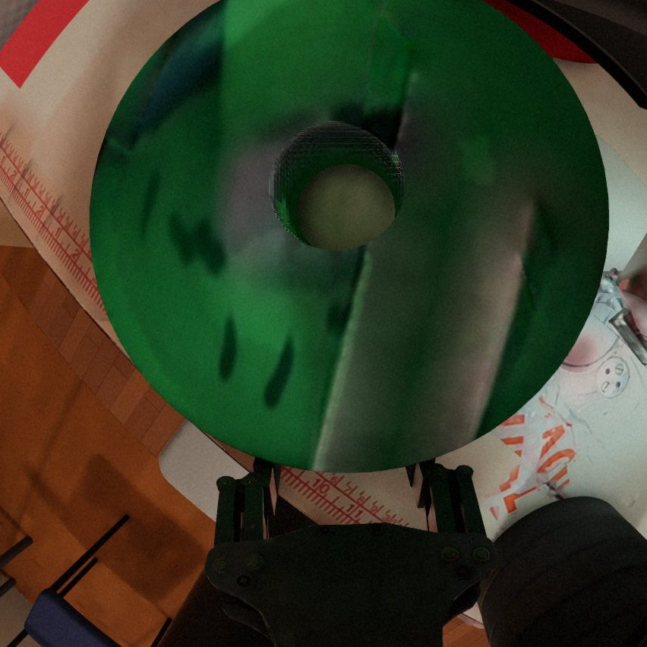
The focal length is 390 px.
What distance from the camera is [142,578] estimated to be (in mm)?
1172

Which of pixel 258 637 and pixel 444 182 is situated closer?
pixel 444 182

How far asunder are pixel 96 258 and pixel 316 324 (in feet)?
0.32

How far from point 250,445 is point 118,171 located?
124mm

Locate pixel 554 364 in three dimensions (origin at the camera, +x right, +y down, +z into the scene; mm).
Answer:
(86, 16, 127)

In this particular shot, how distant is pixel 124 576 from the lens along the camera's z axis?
3.889 ft

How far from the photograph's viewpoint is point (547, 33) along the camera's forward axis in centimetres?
14.7

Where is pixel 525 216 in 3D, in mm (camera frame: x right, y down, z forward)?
(72, -38, 123)

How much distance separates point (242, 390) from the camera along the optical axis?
142 mm

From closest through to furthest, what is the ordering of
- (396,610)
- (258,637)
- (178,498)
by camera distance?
1. (396,610)
2. (258,637)
3. (178,498)

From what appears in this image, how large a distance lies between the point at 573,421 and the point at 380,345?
145mm

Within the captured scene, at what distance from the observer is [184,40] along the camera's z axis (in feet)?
0.43

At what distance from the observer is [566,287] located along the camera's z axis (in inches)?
4.86

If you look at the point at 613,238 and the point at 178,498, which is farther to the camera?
the point at 178,498

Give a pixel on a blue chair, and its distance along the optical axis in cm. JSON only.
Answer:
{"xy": [62, 639], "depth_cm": 68.7}

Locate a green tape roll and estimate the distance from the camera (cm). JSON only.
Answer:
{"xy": [233, 317], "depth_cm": 13.9}

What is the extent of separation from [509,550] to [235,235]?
8.61 inches

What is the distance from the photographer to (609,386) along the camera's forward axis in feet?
0.60

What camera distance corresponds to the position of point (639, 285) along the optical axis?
0.09 meters
